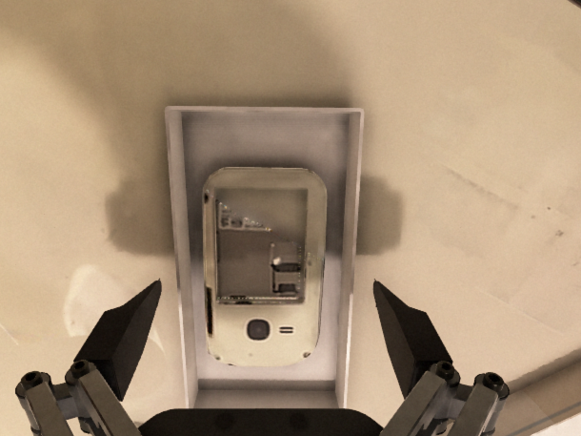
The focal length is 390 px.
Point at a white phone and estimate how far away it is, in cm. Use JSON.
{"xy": [236, 287], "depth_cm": 19.2}
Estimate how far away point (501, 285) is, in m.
0.21
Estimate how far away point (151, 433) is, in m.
0.10
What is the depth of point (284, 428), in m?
0.10
